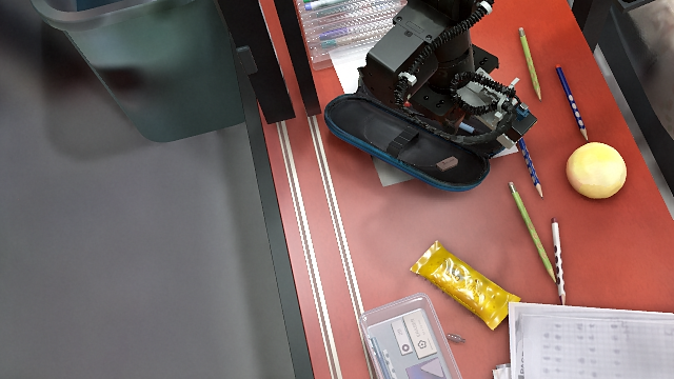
The green pencil @ (532, 77) is how far from the camera?
A) 30.5cm B) 44.6cm C) 95.0cm D) 65.1cm
Answer: C
distance from camera to the spot at pixel (149, 187)?
A) 327.8cm B) 183.5cm C) 585.7cm D) 102.7cm
Answer: B
Estimate the distance between the camera and the spot at pixel (620, 200).
A) 406.8cm B) 86.6cm C) 242.9cm D) 145.1cm
Answer: B
What's the camera depth reading for the yellow snack packet @ (441, 261)?
A) 153.6cm B) 84.7cm
Answer: B
I want to know how far the yellow snack packet @ (441, 261) is from the green pencil @ (532, 77).
A) 42.6cm B) 30.2cm
Answer: B
